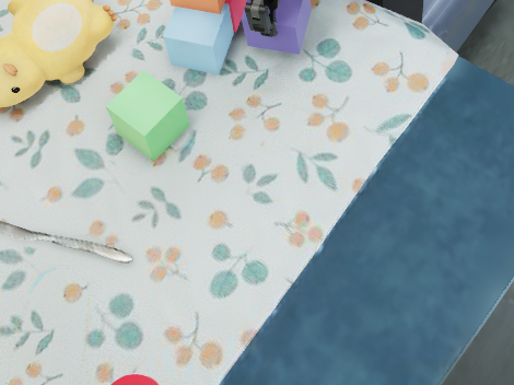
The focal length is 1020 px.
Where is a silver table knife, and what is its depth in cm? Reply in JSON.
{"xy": [69, 241], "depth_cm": 129.1}
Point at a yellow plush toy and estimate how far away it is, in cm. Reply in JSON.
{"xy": [25, 56], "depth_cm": 137.2}
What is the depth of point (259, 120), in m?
1.337
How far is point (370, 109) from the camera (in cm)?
131.4
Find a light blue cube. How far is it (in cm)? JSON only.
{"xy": [207, 51], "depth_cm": 134.8}
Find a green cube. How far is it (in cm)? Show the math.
Pixel: (158, 114)
Edge pixels: (123, 89), (174, 139)
Size in the image = √((174 − 123)² + (139 − 89)²) = 71 px
Actual size ≈ 9.6 cm
Depth = focal length × actual size ÷ size in the image = 1020 × 9.6 ÷ 71 = 137.9 cm
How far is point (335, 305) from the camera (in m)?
1.186
